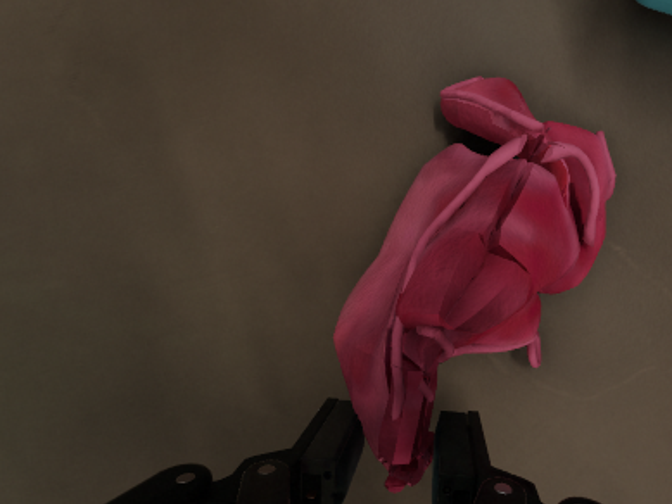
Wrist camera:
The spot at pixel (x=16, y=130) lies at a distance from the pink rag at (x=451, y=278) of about 25.6 centimeters.
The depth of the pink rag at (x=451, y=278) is 12.4 centimeters.
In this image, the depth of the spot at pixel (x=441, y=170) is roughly 17.7 centimeters.
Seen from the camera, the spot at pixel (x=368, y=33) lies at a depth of 21.0 centimeters.
